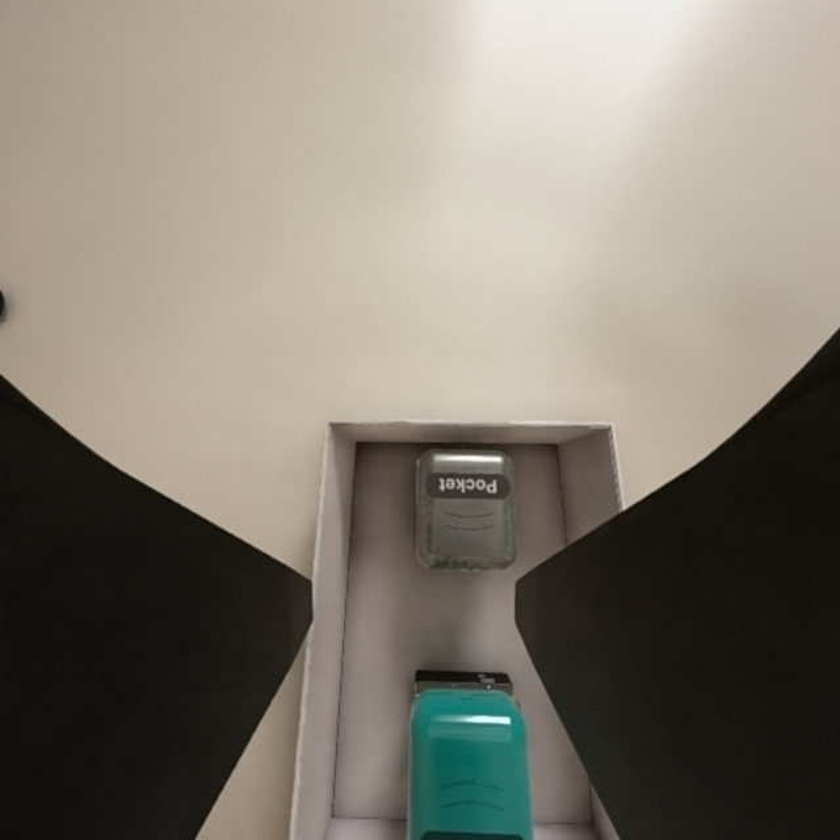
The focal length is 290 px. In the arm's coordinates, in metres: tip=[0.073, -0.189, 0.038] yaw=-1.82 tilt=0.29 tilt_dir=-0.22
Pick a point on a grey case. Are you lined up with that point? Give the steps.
Grey case: at (446, 516)
Where the gripper would land: (417, 547)
Offset right in the picture: about 0.012 m
Offset up in the picture: about 0.018 m
Picture right, in the arm's axes = (cos(yaw), sin(yaw)) = (cos(-1.82), sin(-1.82)) = (-0.247, -0.969)
Picture up, in the arm's axes = (-sin(yaw), cos(yaw)) = (0.969, -0.247)
Move = offset right * picture right + offset up * picture up = 0.012 * (-0.247, -0.969) + 0.018 * (0.969, -0.247) = (0.014, -0.016) m
New position = tip + move = (0.073, -0.189) + (0.014, -0.016) = (0.087, -0.205) m
Length of the move = sqrt(0.014^2 + (-0.016)^2) = 0.021 m
Lined up (within 0.02 m)? 0.021 >= 0.02, so no
